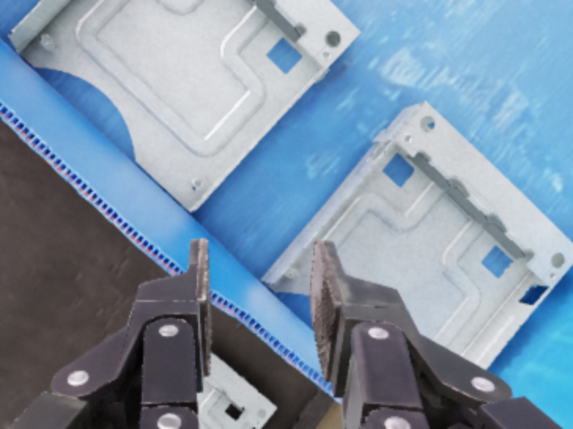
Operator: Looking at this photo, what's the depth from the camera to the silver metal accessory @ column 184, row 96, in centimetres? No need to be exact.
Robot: Approx. 27 centimetres.
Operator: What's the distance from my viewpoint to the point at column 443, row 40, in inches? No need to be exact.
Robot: Approx. 12 inches.
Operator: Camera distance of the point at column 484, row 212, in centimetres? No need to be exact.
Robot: Approx. 29 centimetres.
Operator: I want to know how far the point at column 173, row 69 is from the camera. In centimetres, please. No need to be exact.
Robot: Approx. 27 centimetres.
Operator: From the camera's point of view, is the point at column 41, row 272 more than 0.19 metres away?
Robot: Yes.
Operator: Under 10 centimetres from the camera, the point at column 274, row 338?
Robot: No.
